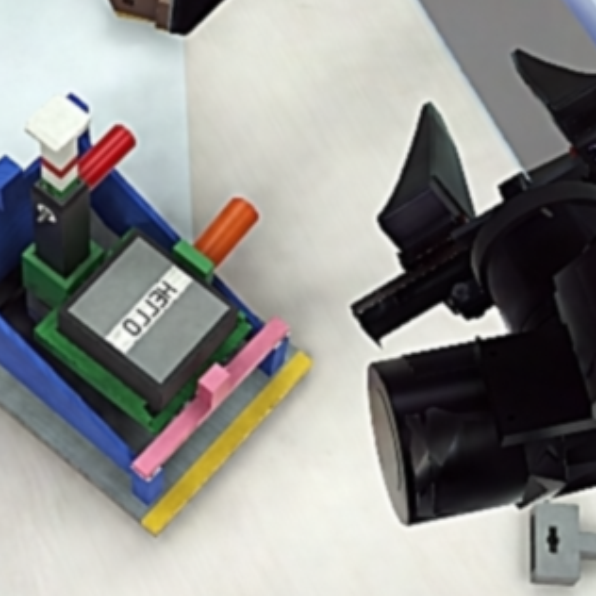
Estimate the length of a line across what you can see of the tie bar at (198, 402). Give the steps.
Actual span ≈ 11.2 cm
Edges: (135, 469), (279, 319)
Span in the image = √((279 - 135)² + (469 - 319)²) = 208 px
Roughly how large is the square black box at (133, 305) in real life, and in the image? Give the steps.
Actual span ≈ 7.3 cm
Edges: (95, 271), (201, 367)
Span in the image = √((201 - 95)² + (367 - 271)²) = 143 px
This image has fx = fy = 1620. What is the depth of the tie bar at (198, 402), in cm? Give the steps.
Distance from the camera = focal length × actual span / span in the image = 1620 × 11.2 / 208 = 87.2 cm
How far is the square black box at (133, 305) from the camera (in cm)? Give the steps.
Distance from the camera = focal length × actual span / span in the image = 1620 × 7.3 / 143 = 82.7 cm
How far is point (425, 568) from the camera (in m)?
0.87
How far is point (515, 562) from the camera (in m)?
0.88
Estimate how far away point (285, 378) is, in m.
0.89
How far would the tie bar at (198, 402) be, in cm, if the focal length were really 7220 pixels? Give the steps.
Distance from the camera = focal length × actual span / span in the image = 7220 × 11.2 / 208 = 388.8 cm
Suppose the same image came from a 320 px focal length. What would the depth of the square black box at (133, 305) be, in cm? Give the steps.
Distance from the camera = focal length × actual span / span in the image = 320 × 7.3 / 143 = 16.3 cm
